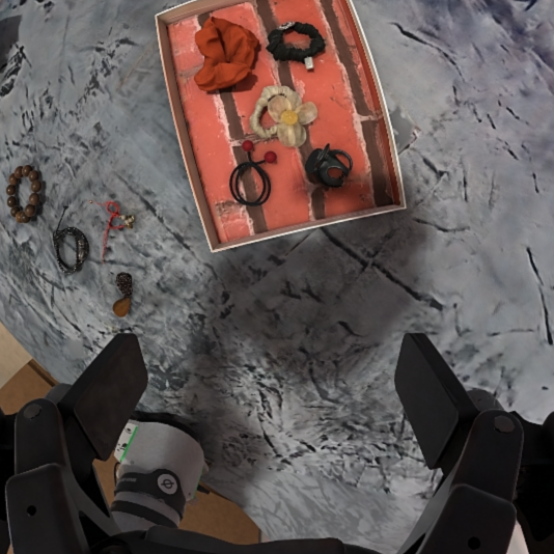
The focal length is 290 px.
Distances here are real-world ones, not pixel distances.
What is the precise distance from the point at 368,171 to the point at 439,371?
0.326 metres

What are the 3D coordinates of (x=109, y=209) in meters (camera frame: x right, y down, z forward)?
(-0.235, -0.098, 0.359)

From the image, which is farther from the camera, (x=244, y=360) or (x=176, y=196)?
(x=244, y=360)

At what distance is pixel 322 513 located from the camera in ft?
1.577

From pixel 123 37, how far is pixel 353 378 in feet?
2.056

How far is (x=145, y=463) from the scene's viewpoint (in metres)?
0.367

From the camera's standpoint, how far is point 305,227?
1.087 feet

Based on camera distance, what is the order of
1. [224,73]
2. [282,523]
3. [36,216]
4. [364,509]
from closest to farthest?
[224,73] → [36,216] → [364,509] → [282,523]

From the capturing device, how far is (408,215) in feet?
1.191

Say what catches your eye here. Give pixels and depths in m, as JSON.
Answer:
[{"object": "black scrunchie", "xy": [291, 53], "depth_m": 0.280}, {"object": "black braided bracelet", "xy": [79, 253], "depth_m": 0.364}, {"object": "cream flower scrunchie", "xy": [286, 112], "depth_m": 0.301}, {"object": "brown wooden bead bracelet", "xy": [27, 216], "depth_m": 0.341}, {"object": "orange scrunchie", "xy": [232, 49], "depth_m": 0.271}, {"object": "brown teardrop pendant", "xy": [121, 307], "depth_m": 0.397}]

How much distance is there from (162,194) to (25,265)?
12.11 inches

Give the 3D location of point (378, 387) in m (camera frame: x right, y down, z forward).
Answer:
(0.164, 0.179, 0.433)

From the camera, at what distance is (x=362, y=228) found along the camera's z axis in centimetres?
37.1

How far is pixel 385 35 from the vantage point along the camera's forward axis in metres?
0.279

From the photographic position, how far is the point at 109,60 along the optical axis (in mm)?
292

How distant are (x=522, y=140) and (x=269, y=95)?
0.394 m

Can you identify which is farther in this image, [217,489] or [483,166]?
[217,489]

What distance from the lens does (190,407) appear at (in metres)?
0.473
